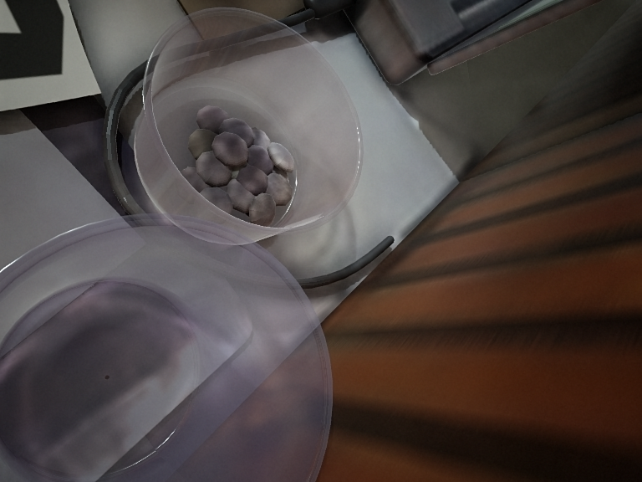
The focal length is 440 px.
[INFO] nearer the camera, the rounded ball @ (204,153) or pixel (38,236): Pixel (38,236).
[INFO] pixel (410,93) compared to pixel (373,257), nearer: Pixel (373,257).
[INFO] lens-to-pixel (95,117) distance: 123 millimeters.
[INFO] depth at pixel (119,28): 135 millimeters.
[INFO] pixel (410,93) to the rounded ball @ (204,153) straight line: 108 millimeters.
